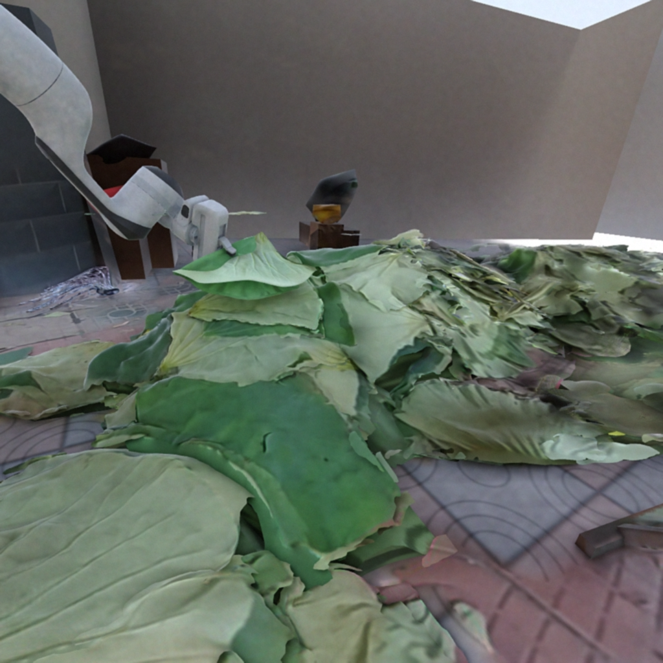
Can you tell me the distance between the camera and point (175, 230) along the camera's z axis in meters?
0.85

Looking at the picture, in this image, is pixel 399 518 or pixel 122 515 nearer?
pixel 122 515

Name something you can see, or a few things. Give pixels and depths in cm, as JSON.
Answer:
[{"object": "big pale leaf", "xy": [96, 519], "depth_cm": 42.6}, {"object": "dark green leaf", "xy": [309, 498], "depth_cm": 49.6}]

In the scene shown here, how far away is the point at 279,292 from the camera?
792 mm

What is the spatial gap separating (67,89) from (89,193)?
18.0cm

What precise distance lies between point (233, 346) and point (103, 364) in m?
0.34

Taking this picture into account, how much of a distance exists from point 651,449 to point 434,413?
1.535 ft

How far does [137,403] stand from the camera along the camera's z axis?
24.23 inches

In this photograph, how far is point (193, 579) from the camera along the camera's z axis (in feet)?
1.21

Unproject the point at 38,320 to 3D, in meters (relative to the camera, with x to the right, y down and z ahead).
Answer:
(-1.141, -0.044, 1.319)

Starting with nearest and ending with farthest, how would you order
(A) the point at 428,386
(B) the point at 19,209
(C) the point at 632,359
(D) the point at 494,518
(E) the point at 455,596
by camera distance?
(E) the point at 455,596, (D) the point at 494,518, (A) the point at 428,386, (C) the point at 632,359, (B) the point at 19,209

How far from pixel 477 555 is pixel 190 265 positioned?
78.7 cm

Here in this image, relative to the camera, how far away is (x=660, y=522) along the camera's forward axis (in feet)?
1.89

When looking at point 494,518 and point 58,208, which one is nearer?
point 494,518

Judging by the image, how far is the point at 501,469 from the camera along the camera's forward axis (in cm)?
70.4

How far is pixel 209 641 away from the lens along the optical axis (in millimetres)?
327

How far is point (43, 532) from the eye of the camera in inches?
15.48

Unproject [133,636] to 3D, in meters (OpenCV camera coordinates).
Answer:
(-0.181, 0.279, 0.311)
